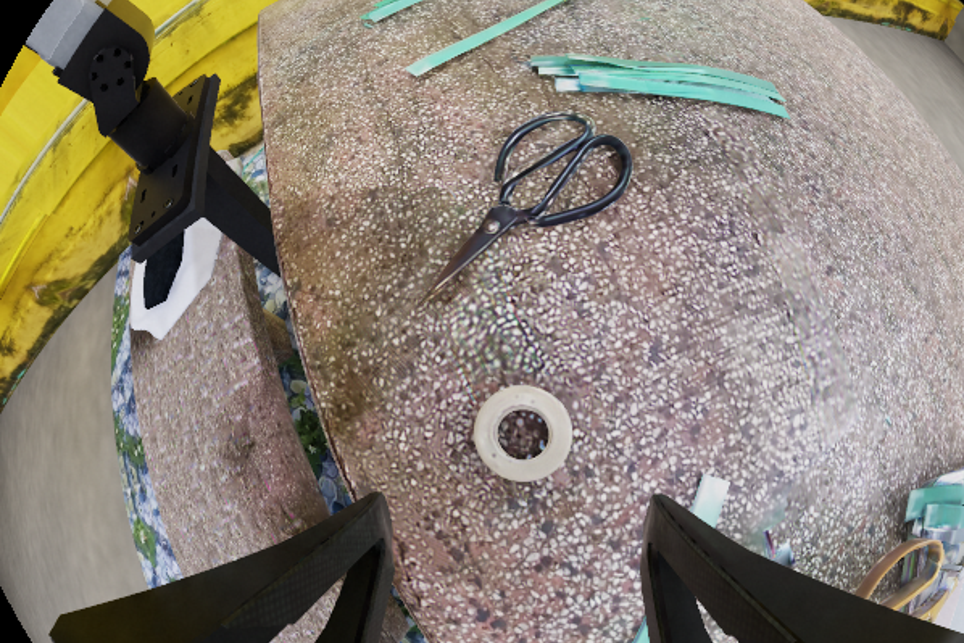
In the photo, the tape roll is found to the right of the gripper.
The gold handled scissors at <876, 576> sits 0.231 m from the gripper's fingertips.
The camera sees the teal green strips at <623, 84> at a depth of 0.236 m.
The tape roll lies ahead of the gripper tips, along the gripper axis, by 0.065 m.
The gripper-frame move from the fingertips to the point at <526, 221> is 0.003 m right, 0.064 m up and 0.146 m forward.
